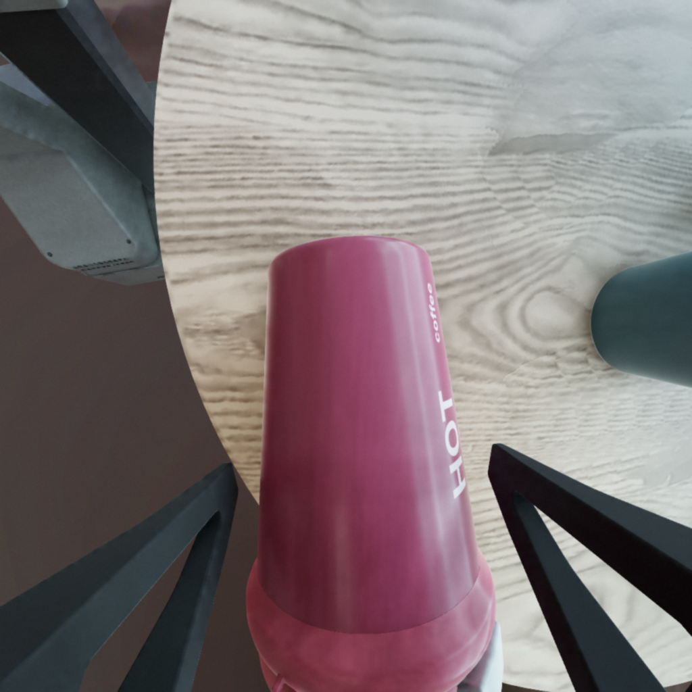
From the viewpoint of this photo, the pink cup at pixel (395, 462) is 0.085 metres away.
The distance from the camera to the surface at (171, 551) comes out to 0.071 metres.
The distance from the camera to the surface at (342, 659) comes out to 0.077 metres.
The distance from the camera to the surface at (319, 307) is 0.091 metres.
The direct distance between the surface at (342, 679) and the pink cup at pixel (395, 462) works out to 0.052 metres.
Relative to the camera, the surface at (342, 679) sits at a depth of 0.075 metres.
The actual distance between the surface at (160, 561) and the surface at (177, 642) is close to 0.028 metres.
